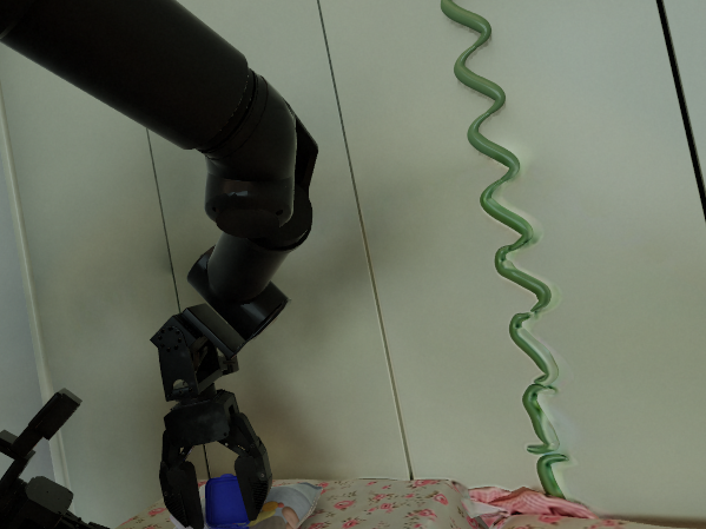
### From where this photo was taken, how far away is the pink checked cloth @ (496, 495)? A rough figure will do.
around 82 cm

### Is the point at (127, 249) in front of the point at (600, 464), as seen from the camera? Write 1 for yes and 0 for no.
0

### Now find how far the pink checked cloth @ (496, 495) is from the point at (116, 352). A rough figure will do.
around 78 cm

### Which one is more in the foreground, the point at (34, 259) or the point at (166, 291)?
the point at (166, 291)

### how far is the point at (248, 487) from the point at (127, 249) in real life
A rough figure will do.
around 59 cm

